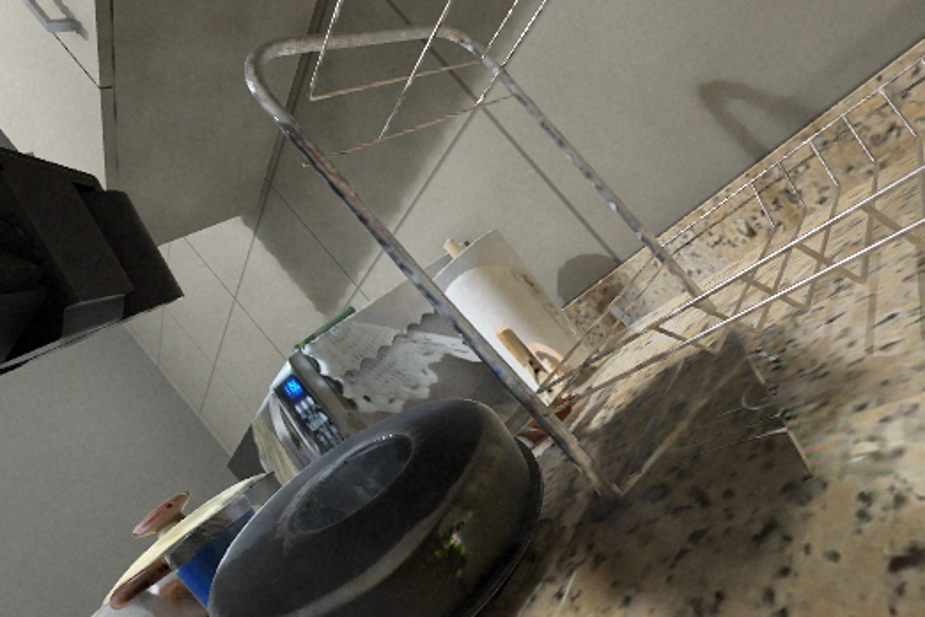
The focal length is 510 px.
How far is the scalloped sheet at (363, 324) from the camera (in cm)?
68.8
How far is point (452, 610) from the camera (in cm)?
30.2
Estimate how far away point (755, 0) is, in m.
0.516
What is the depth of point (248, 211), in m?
1.257
